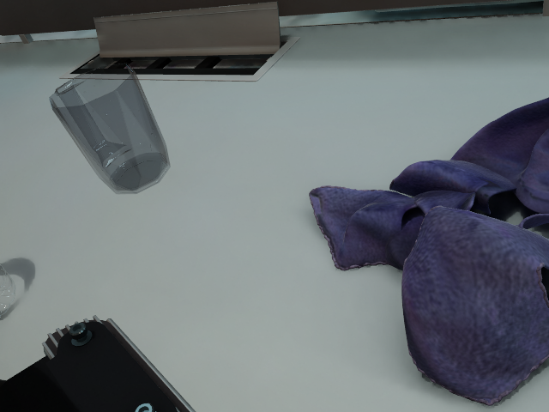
**Say which is nearer to the lens: the surface at (372, 24) or the clear grey mug seen at (138, 158).**
clear grey mug seen at (138, 158)

**What's the camera's distance to the purple cloth seen at (449, 253), in cm? Just the number.**
24

**How far apart are the surface at (244, 164) and the purple cloth seen at (449, 253) in real space, point to point, in cm? Just the number.**
25

**depth from camera for the hatch cover seen at (245, 27)
[cm] Just the number.**
66

**The surface at (246, 194) vs the surface at (11, 158), which is nearer the lens?**
surface at (246, 194)

**How much distance separates the camera from the surface at (253, 39), in cm? Just the number.**
66

**What's the depth of the surface at (93, 313) in this frame, in cm? Just the number.**
36

**depth from camera for the surface at (244, 164)
[cm] Just the number.**
46

